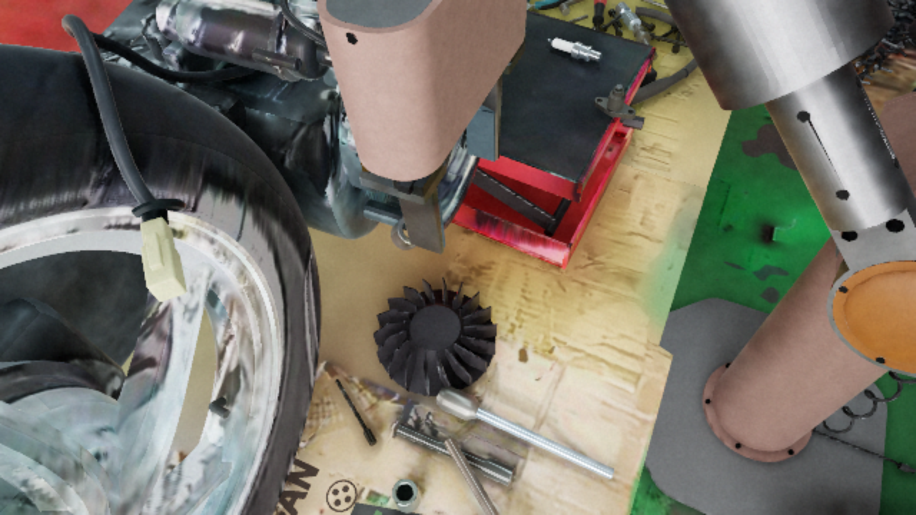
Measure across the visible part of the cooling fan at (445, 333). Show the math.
True size ~ 12.7 cm
Edge pixels: (377, 349), (494, 323)
Size in pixels = sqrt((494 - 377)**2 + (349 - 323)**2) = 120 px
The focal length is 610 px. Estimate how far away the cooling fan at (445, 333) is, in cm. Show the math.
Depth = focal length * true size / size in pixels = 610 * 12.7 / 120 = 64.6 cm
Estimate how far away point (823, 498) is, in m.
1.15
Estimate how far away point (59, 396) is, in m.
0.33
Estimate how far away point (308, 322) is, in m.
0.49
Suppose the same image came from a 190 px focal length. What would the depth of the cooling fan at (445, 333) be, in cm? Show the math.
Depth = focal length * true size / size in pixels = 190 * 12.7 / 120 = 20.1 cm
